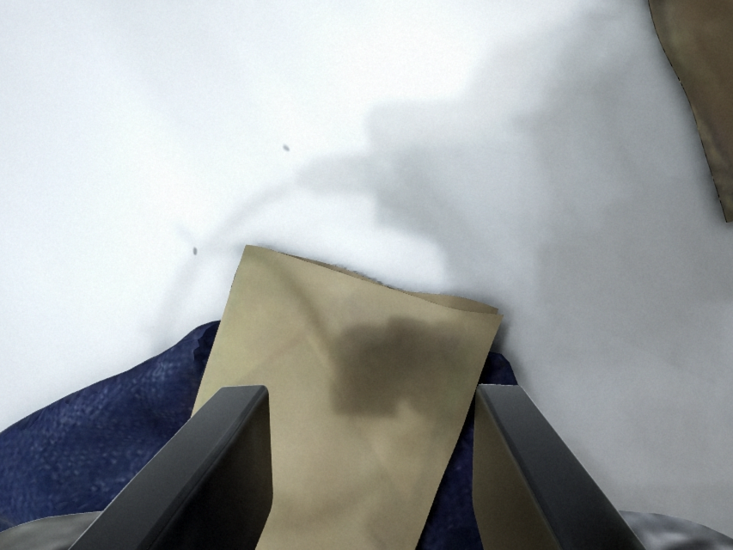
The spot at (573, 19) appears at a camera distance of 13.4 cm.
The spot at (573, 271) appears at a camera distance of 15.2 cm.
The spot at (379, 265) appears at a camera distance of 16.8 cm.
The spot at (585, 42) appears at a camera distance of 13.5 cm.
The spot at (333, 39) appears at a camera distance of 15.1 cm.
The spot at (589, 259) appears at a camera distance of 15.0 cm.
